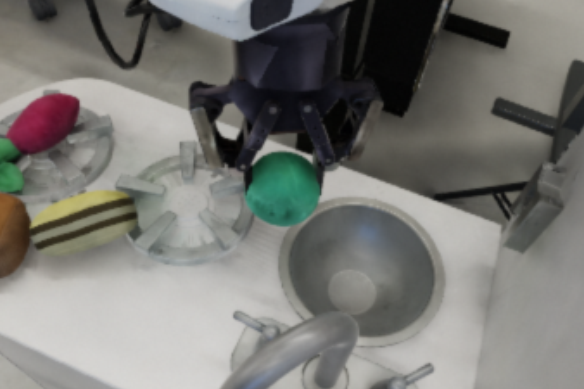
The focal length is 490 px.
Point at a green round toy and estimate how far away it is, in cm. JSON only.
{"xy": [291, 196], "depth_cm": 39.2}
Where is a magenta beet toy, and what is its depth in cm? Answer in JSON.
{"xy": [35, 123], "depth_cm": 45.8}
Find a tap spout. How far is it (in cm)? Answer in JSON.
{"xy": [268, 360], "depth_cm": 25.5}
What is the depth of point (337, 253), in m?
0.542
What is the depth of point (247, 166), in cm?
38.1
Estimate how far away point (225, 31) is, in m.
0.235
